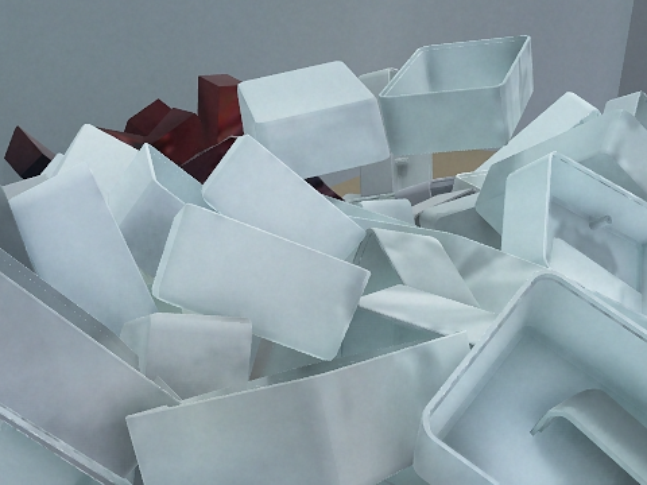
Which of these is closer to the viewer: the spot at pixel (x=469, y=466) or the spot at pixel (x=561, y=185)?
spot at pixel (x=469, y=466)

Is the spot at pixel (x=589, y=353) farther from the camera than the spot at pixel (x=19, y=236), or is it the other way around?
spot at pixel (x=19, y=236)

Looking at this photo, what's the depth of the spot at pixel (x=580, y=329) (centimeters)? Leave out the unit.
31.9

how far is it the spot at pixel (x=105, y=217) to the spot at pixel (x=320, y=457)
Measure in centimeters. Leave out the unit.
13.8

